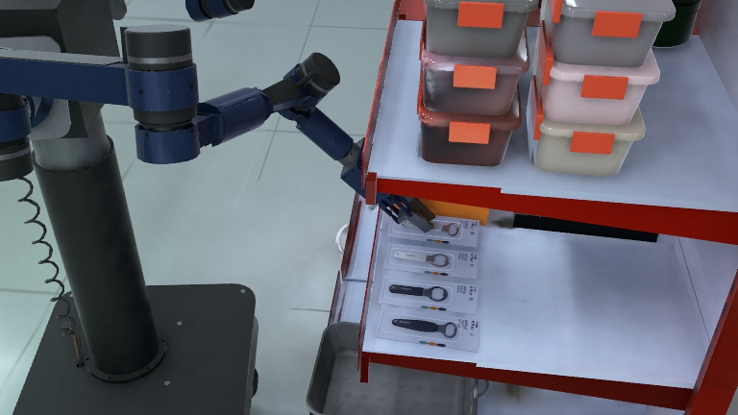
- Estimate how far from the lens the food storage container at column 468, row 85 is. Reply in plain English.
- Depth: 0.95 metres.
- Which sits in front relative to the camera, the point at column 536, row 165 or the point at column 313, row 212? Reply in plain English.
- That would be the point at column 536, row 165.
- Would you say the black bottle opener at column 422, row 293 sits under 3 metres away from the camera?
- yes
- How far back from the lens is the point at column 435, row 139? Reply in plain English.
- Estimated at 1.02 metres.
- How far off is the point at column 420, row 23 from whoever took this picture? Reply in plain English.
- That's 1.40 metres.
